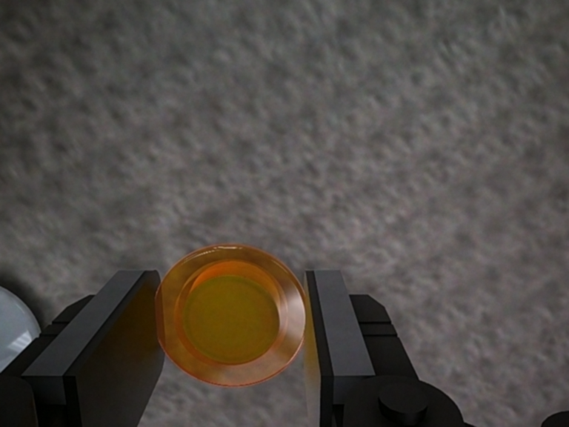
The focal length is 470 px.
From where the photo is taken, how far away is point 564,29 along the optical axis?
9.5 centimetres

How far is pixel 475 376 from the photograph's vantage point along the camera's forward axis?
116 mm

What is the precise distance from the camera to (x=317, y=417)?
2.40 inches

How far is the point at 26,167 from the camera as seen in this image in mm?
102

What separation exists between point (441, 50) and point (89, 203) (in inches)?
3.24

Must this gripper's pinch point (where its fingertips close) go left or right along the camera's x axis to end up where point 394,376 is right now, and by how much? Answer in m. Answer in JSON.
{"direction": "right", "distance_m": 0.023}

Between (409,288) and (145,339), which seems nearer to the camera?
(145,339)

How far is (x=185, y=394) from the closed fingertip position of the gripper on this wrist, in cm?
4.0

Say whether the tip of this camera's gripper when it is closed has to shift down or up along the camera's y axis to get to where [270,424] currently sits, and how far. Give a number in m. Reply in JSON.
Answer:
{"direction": "down", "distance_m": 0.032}

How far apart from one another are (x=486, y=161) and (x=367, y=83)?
0.031 meters

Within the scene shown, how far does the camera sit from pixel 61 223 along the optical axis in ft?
0.347

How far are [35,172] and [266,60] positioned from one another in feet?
0.184

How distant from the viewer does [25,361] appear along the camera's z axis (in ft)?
0.217

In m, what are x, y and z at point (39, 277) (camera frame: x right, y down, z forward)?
(-0.057, 0.015, 0.109)

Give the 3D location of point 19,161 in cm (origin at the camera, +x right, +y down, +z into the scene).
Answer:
(-5.8, -1.1, 10.2)

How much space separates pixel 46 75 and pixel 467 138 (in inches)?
3.53

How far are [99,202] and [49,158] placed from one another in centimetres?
1.4

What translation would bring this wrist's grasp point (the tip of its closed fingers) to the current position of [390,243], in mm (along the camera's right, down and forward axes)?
(34, -15, 18)

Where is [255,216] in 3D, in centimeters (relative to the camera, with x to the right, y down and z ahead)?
(-0.7, 0.1, 10.5)

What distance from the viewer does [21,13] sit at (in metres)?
0.094

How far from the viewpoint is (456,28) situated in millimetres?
95

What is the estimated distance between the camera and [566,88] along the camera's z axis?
0.098 meters

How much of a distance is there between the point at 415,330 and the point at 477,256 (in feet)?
0.075
